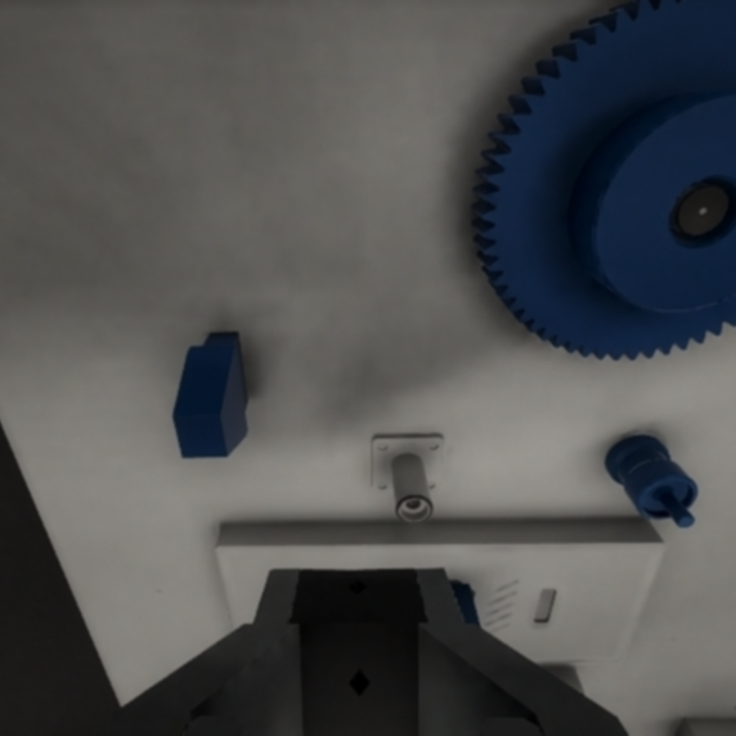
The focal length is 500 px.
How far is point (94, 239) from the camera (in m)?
0.10
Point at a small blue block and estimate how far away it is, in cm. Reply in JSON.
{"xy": [212, 370], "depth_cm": 9.6}
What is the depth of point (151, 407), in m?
0.12
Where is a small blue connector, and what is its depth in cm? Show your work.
Location: (624, 460)
Endpoints: (631, 501), (677, 464)
Size in pixels = sqrt((677 - 631)^2 + (501 - 464)^2) = 59 px
Real size ≈ 1.3 cm
Distance from the camera = focal length * real size / size in pixels = 500 * 1.3 / 59 = 11.0 cm
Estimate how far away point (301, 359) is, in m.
0.11
